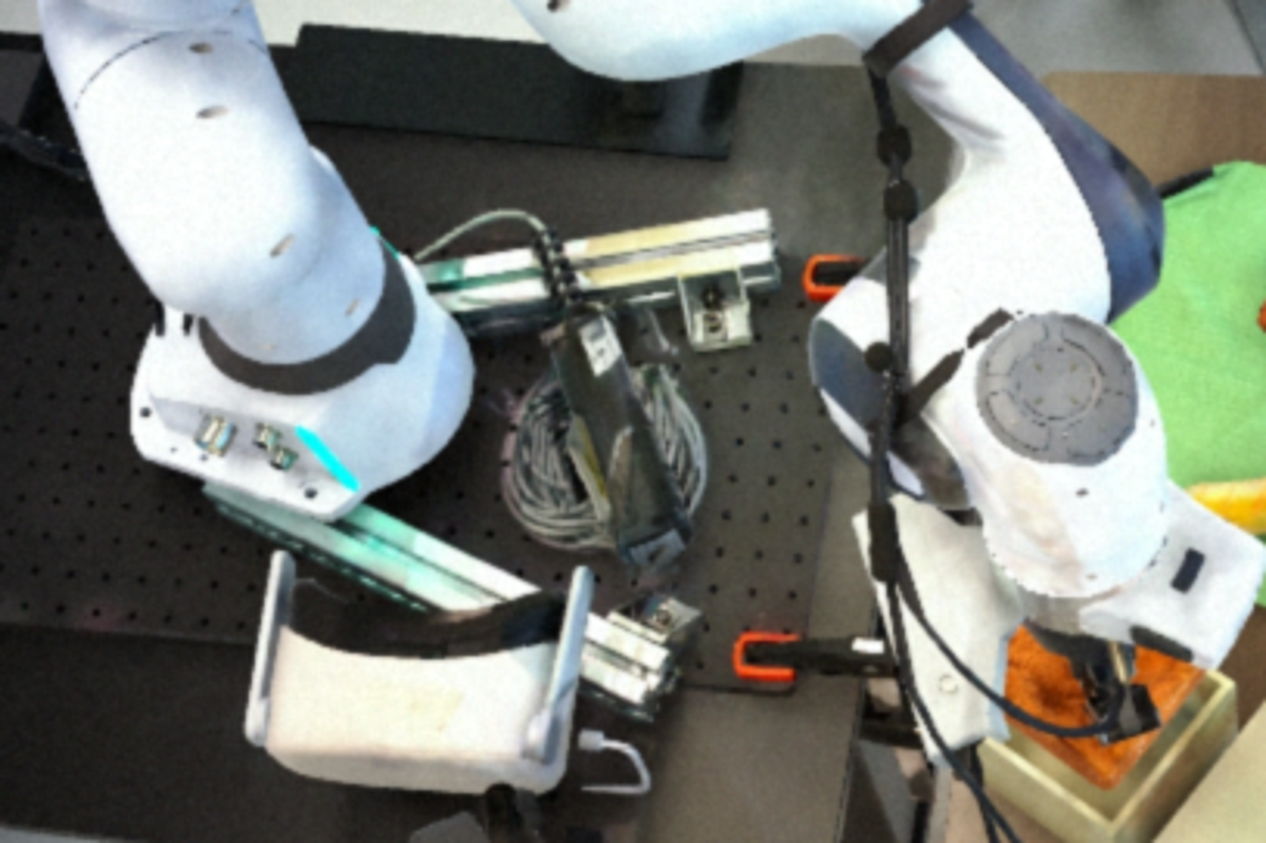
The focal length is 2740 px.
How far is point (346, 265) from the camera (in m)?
1.565
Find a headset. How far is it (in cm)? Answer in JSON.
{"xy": [521, 676], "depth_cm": 153.6}
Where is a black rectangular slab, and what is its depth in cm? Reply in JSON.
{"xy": [377, 91], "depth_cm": 192.0}
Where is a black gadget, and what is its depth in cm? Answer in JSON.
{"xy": [657, 524], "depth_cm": 167.2}
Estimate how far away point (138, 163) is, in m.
1.382
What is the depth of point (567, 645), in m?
1.542
